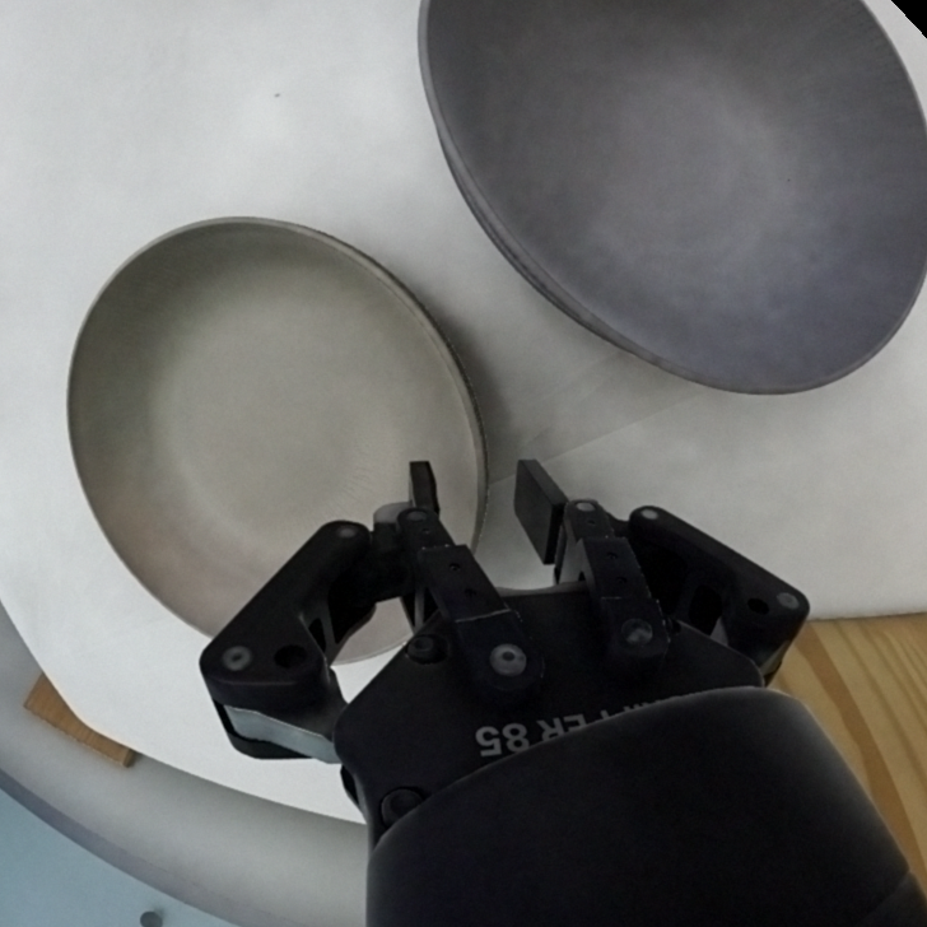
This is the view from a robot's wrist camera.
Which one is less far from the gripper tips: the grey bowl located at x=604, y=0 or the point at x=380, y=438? The point at x=380, y=438
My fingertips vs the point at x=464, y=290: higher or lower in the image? Lower
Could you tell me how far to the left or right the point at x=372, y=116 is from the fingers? Left by 0.036 m
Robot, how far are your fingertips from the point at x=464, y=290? 0.091 m
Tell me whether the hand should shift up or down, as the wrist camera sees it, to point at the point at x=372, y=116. Up
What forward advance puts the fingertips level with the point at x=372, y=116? 0.071 m
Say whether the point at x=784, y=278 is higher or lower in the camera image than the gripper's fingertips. Higher
